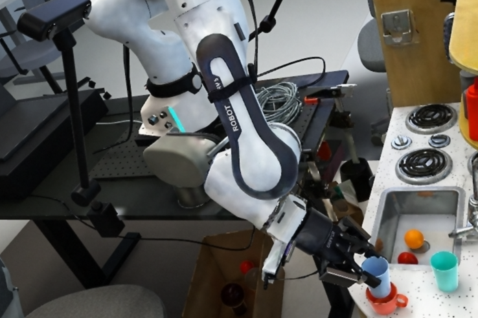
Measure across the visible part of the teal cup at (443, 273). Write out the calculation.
Real size ≈ 7.6 cm
Edge pixels: (443, 251), (443, 292)
Size in the image = 292 - 251 = 41 px
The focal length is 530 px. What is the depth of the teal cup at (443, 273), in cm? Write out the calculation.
Distance from the camera = focal length × real size / size in the image = 530 × 7.6 / 41 = 98.2 cm
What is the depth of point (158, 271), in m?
2.124
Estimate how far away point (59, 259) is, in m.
2.385
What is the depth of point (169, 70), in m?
1.240
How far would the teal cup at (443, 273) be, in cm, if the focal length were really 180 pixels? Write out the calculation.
Distance from the camera = focal length × real size / size in the image = 180 × 7.6 / 41 = 33.4 cm
